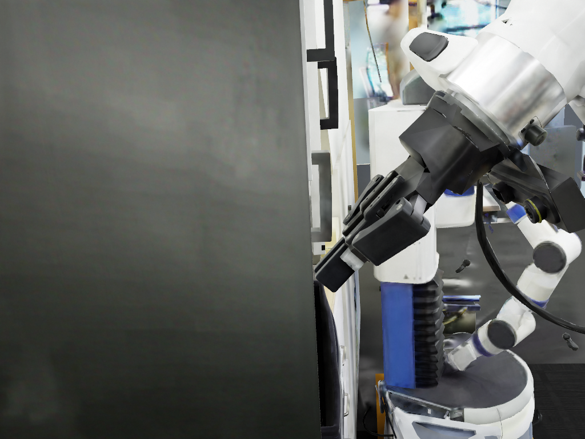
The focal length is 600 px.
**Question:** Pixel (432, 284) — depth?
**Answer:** The distance between the lens and pixel (432, 284) is 1990mm.

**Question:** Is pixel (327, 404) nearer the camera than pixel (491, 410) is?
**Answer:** yes

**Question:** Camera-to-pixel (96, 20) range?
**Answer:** As far as I can tell, pixel (96, 20) is 338mm from the camera.

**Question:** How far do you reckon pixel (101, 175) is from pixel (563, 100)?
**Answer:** Going straight from pixel (101, 175) to pixel (563, 100) covers 330mm.

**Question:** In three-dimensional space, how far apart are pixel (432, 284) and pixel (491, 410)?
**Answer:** The real-world distance between pixel (432, 284) and pixel (491, 410) is approximately 454mm.

